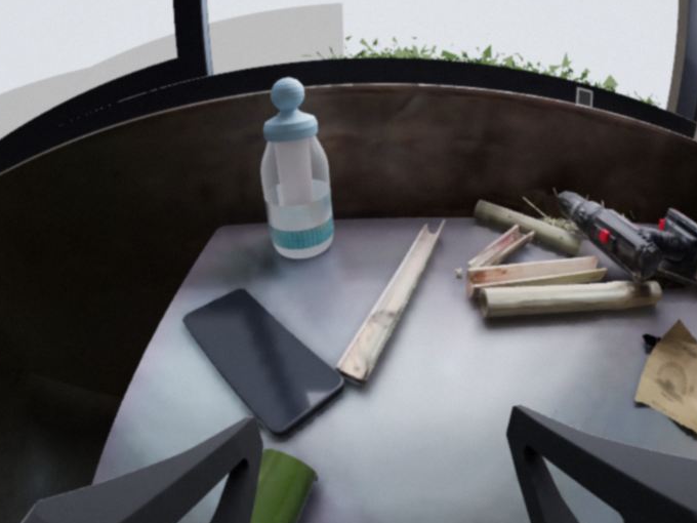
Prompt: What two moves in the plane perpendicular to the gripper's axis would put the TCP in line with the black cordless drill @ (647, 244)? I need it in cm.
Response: right: 32.0 cm / up: 2.7 cm

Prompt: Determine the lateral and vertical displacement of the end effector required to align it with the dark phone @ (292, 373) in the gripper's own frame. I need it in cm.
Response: left: 7.2 cm / down: 7.8 cm

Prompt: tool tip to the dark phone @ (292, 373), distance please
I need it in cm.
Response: roughly 18.4 cm

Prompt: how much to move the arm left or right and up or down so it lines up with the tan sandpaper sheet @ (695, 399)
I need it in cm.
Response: right: 33.1 cm / down: 10.9 cm

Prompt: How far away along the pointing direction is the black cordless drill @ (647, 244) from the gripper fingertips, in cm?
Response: roughly 20.3 cm

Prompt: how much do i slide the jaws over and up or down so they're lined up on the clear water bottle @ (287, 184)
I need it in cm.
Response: left: 9.7 cm / up: 7.6 cm

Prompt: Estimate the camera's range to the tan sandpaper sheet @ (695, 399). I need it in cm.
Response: roughly 20.4 cm

